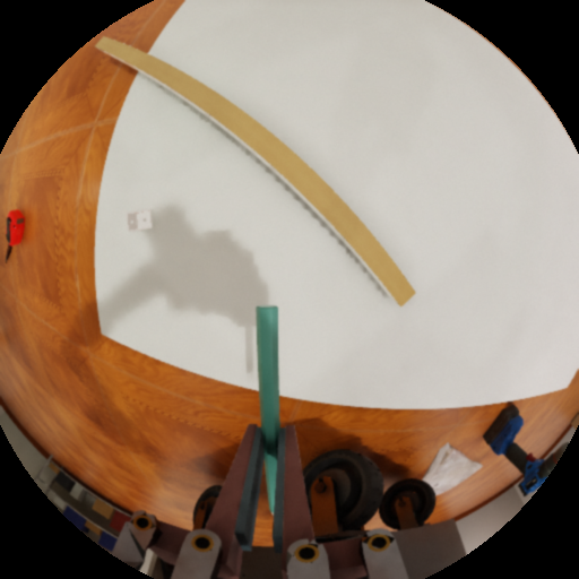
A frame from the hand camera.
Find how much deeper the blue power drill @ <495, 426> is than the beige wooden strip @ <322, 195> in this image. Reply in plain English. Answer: Roughly 177 mm.
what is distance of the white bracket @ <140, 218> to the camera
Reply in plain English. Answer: Looks like 194 mm.
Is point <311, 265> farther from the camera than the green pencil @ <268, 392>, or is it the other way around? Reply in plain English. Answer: It's point <311, 265>.
